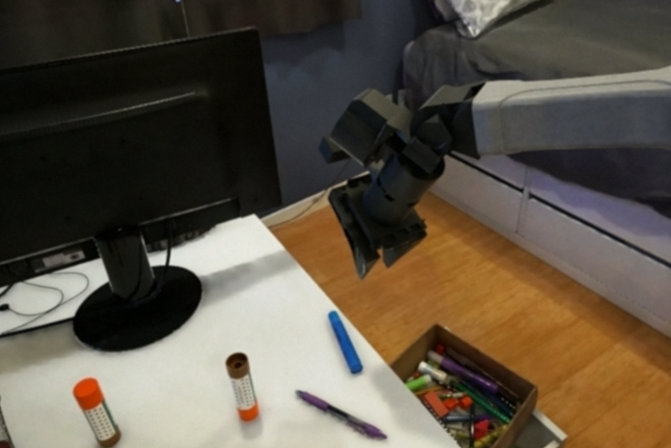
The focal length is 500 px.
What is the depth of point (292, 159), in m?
2.253
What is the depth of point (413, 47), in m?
2.285
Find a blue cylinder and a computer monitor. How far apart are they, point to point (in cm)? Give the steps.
Blue cylinder: pixel (349, 352), depth ≈ 74.8 cm
Computer monitor: pixel (192, 125), depth ≈ 76.0 cm
Gap across the image ≈ 41.2 cm
Depth gap = 76.0 − 74.8 = 1.2 cm
Distance = √(gap across the image² + depth gap²) = √(41.2² + 1.2²) = 41.2 cm
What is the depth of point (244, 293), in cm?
89.4
